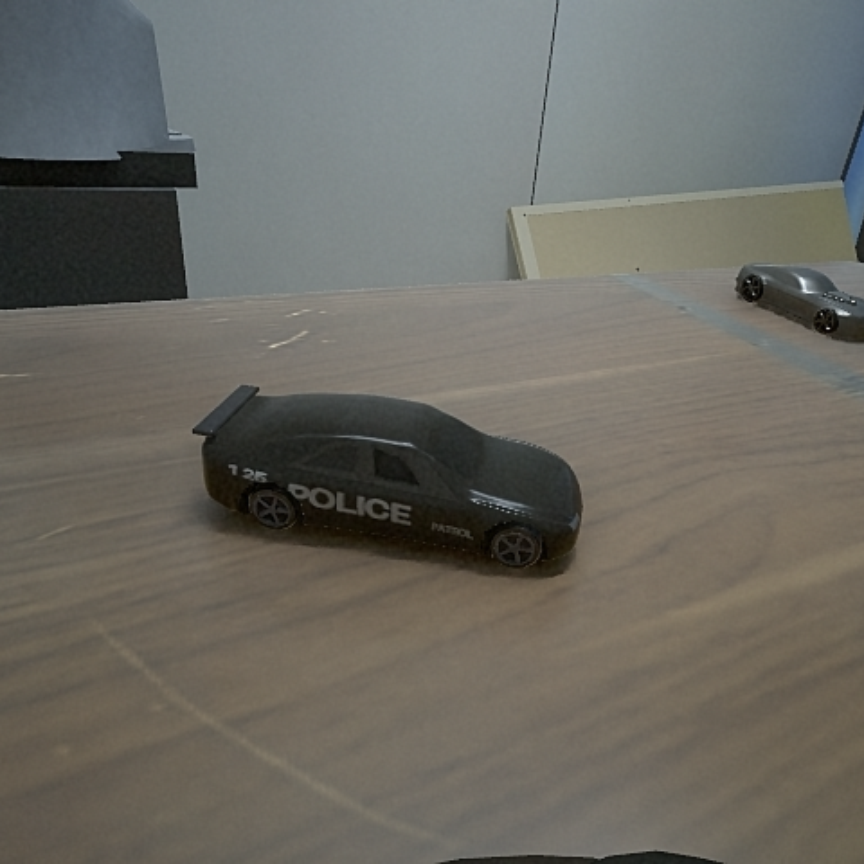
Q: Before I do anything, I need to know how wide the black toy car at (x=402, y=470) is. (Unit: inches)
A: Approximately 1.2 inches.
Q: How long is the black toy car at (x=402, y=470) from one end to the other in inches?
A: Approximately 3.2 inches.
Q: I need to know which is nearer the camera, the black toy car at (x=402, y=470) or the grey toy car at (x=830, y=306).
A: The black toy car.
